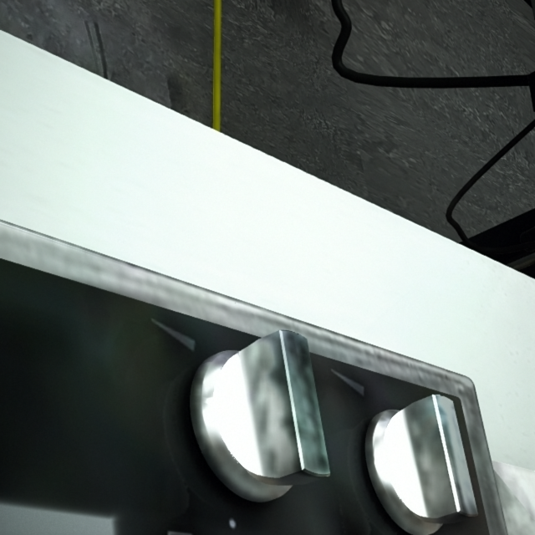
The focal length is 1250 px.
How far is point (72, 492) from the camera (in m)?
0.293
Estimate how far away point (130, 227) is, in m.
0.359
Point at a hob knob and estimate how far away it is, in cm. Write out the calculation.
Pixel: (410, 474)
Endpoints: (368, 478), (465, 456)
Size in pixels = √((465 − 368)² + (478 − 456)²) = 99 px
Actual size ≈ 3.3 cm
Depth = focal length × actual size / size in pixels = 1250 × 3.3 / 99 = 41.7 cm
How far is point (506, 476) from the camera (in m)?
0.468
